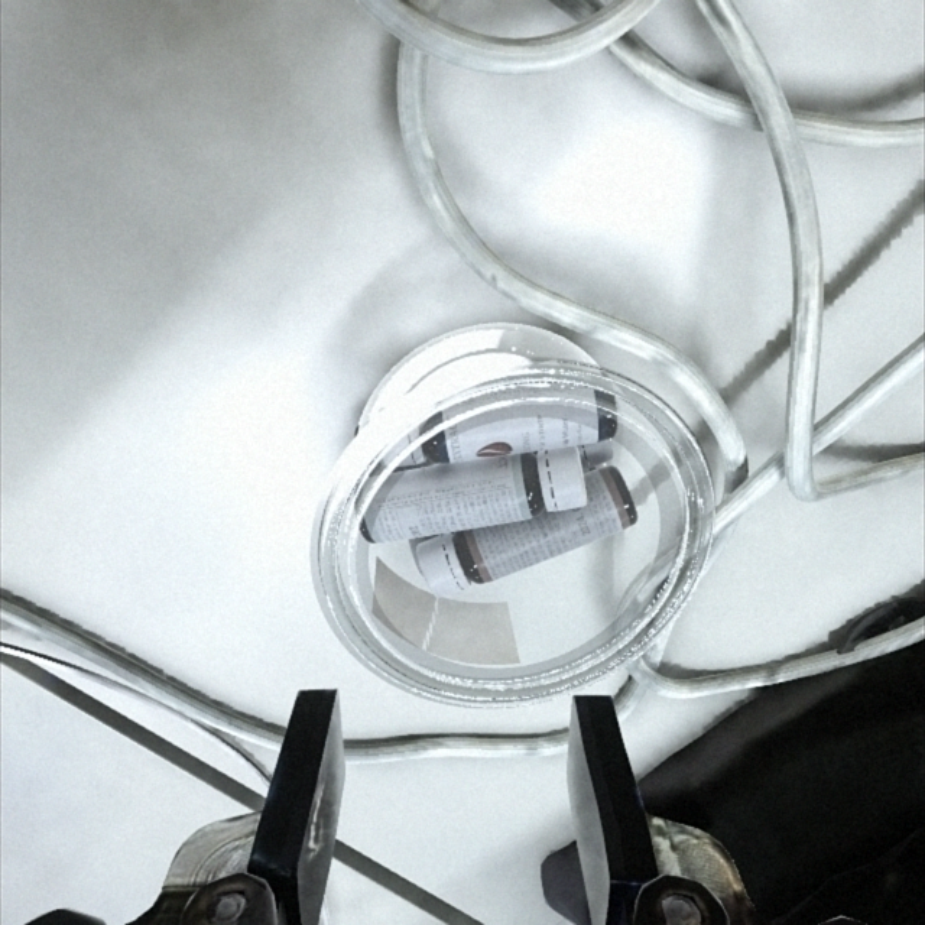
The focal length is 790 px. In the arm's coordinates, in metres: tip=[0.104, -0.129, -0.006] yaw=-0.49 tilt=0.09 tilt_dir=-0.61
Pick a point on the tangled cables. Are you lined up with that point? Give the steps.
Tangled cables: at (421, 19)
Spot straight below the gripper: (429, 487)
Gap right in the image ~ 0.001 m
Gap up in the image ~ 0.119 m
Image right, in the arm's axes = (cos(yaw), sin(yaw)) = (cos(-0.49), sin(-0.49)) = (0.882, -0.471)
Image up, in the arm's axes = (-sin(yaw), cos(yaw)) = (0.471, 0.882)
Move = gap right * image right + gap up * image up = 0.001 * (0.882, -0.471) + 0.119 * (0.471, 0.882) = (0.057, 0.104) m
Target = tip + move = (0.104, -0.129) + (0.057, 0.104) = (0.161, -0.025) m
Length of the move = sqrt(0.057**2 + 0.104**2) = 0.119 m
Lined up (within 0.02 m)? 0.119 >= 0.02, so no
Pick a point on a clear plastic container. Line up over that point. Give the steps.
Clear plastic container: at (545, 344)
Spot straight below the gripper: (429, 487)
Gap right in the image ~ 0.042 m
Gap up in the image ~ 0.027 m
Image right, in the arm's axes = (cos(yaw), sin(yaw)) = (cos(-0.49), sin(-0.49)) = (0.882, -0.471)
Image up, in the arm's axes = (-sin(yaw), cos(yaw)) = (0.471, 0.882)
Move = gap right * image right + gap up * image up = 0.042 * (0.882, -0.471) + 0.027 * (0.471, 0.882) = (0.050, 0.004) m
Target = tip + move = (0.104, -0.129) + (0.050, 0.004) = (0.154, -0.125) m
Length of the move = sqrt(0.050**2 + 0.004**2) = 0.050 m
Lined up to begin with (within 0.02 m)? 0.050 >= 0.02, so no
